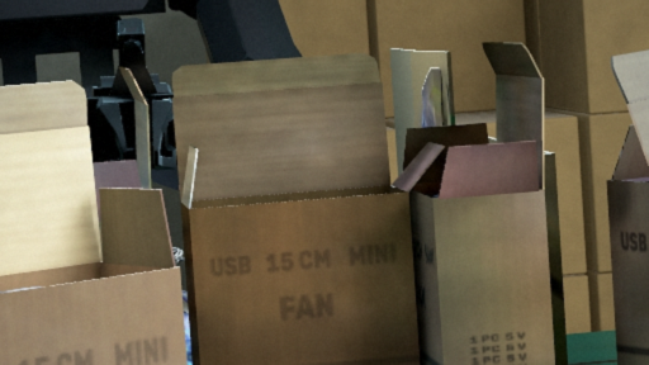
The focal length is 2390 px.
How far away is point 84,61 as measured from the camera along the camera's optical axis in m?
2.890

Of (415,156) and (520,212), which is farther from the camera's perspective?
(415,156)

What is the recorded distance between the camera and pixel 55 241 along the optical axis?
163.3cm

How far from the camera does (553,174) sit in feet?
7.594

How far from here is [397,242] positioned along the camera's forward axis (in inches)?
82.28

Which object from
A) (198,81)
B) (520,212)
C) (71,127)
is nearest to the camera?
(71,127)

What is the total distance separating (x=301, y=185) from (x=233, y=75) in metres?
0.118

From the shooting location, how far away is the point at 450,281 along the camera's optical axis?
2012mm

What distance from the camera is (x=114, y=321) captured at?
5.087ft

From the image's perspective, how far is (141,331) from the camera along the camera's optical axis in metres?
1.564

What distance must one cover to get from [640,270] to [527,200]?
0.118 m

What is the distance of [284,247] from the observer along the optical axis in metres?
2.076

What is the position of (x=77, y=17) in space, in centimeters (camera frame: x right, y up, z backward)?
(-28.5, 19.1, -276.0)

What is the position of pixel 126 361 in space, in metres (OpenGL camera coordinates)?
(-0.129, -0.117, -1.556)

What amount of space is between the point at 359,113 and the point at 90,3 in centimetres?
66.7

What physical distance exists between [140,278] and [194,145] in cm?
60.6

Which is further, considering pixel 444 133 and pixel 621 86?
pixel 444 133
